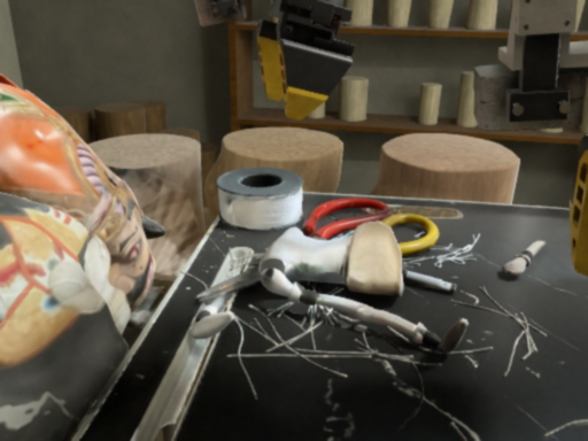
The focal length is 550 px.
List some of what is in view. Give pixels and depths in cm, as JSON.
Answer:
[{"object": "white tape roll", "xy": [280, 187], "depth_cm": 53.5}]

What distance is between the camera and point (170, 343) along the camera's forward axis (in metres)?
0.36

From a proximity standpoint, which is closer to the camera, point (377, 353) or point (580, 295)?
point (377, 353)

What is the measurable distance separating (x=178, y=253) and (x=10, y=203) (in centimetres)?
96.9

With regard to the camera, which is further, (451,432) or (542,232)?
(542,232)

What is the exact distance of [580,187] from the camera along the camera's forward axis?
0.935 ft

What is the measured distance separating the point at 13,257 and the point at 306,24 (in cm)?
27.5

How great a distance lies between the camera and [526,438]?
29.0cm

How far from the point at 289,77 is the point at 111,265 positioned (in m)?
0.20

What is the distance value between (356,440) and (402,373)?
64 millimetres

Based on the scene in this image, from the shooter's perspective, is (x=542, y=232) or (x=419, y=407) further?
(x=542, y=232)

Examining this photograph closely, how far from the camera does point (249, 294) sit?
421 mm

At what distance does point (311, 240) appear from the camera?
1.386ft

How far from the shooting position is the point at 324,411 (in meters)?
0.31

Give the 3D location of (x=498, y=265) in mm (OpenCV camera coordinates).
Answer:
(176, 39, 472)

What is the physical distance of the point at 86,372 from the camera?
30.6 cm

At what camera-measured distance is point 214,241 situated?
0.51 m

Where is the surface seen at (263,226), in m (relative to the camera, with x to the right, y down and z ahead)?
(-0.029, 0.006, 0.529)
